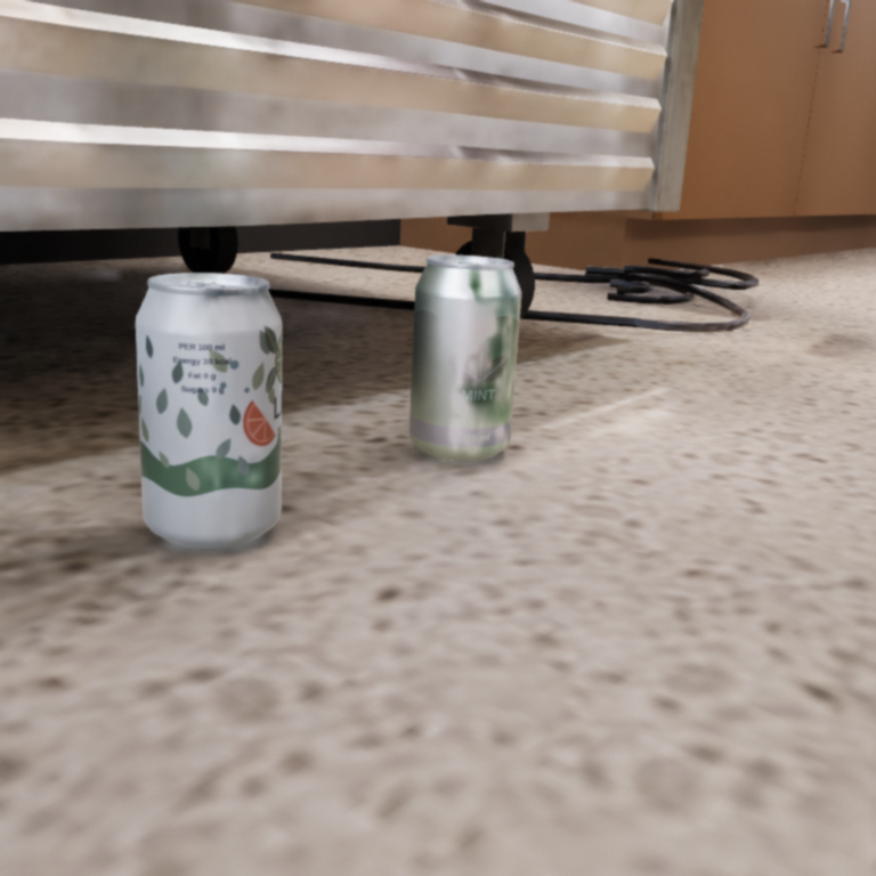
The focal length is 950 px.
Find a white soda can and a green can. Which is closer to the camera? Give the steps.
White soda can: pixel (224, 503), depth ≈ 43.1 cm
Green can: pixel (468, 327), depth ≈ 56.1 cm
Compare the depths: 43.1 < 56.1
Answer: white soda can
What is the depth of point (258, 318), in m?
0.420
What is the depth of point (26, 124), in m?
0.478
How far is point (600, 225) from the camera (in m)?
1.678
